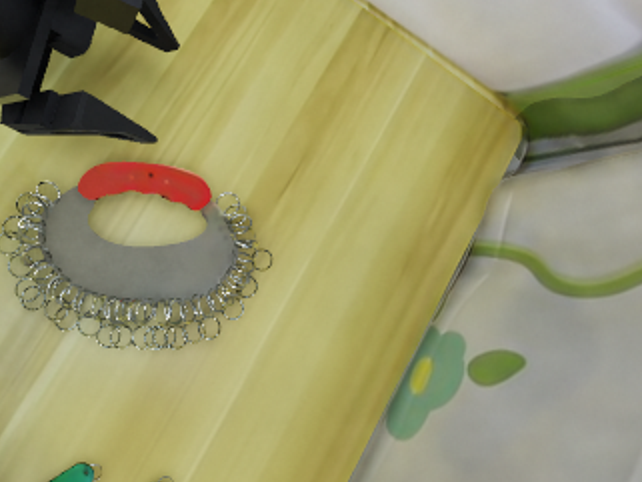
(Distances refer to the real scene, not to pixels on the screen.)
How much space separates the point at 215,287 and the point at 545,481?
0.275 metres

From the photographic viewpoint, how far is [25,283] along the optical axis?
363 mm

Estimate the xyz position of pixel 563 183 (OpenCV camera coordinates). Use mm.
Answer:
(198, -53, 443)

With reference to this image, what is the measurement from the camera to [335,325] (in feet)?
1.556

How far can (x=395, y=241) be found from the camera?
0.501 meters

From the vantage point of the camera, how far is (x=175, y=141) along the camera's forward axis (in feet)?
1.364

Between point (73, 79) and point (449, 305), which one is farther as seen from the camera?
point (449, 305)

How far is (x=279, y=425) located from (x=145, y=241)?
0.729ft

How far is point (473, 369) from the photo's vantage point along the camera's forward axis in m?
0.422

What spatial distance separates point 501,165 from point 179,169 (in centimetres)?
35.8

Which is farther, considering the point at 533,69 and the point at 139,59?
the point at 533,69

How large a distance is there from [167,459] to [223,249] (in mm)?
203

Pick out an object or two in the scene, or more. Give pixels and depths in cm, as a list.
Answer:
- green key tag [81, 473]: 37.5 cm
- grey keyring rack [61, 227]: 37.0 cm

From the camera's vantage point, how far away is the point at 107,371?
0.390 metres

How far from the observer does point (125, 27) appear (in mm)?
161

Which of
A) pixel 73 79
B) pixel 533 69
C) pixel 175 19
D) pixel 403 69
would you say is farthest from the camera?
pixel 403 69

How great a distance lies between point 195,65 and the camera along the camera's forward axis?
42.4 centimetres

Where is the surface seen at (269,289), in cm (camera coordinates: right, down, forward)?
(-5.8, 4.7, 44.9)
